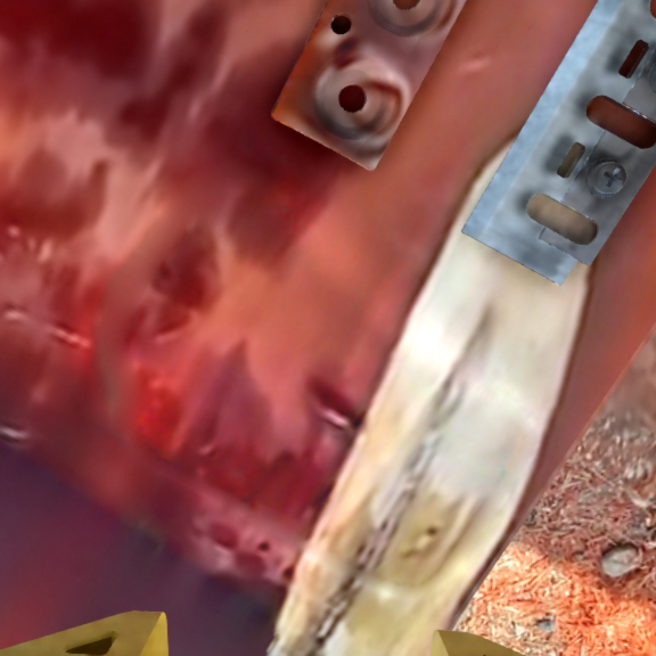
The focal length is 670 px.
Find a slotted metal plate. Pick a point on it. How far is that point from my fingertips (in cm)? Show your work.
Where the fingertips would meet: pixel (297, 645), depth: about 8.8 cm
Slotted metal plate: pixel (604, 157), depth: about 16.3 cm
Ahead = object depth - fingertip depth = 16.3 - 8.8 = 7.5 cm
Right of the fingertips: about 7.9 cm
Down from the fingertips: about -8.3 cm
Distance = sqrt(ahead^2 + right^2 + down^2) = sqrt(7.5^2 + 7.9^2 + (-8.3)^2) = 13.7 cm
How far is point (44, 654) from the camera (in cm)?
7.2
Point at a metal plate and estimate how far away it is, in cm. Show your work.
Pixel: (391, 70)
Edge pixels: (320, 142), (394, 4)
Apparent size = sqrt((394 - 320)^2 + (142 - 4)^2) = 157 px
Actual size: about 3.7 cm
Distance from the camera = focal length * actual size / apparent size = 670 * 3.7 / 157 = 15.8 cm
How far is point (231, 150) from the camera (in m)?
0.171
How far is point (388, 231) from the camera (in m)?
0.174
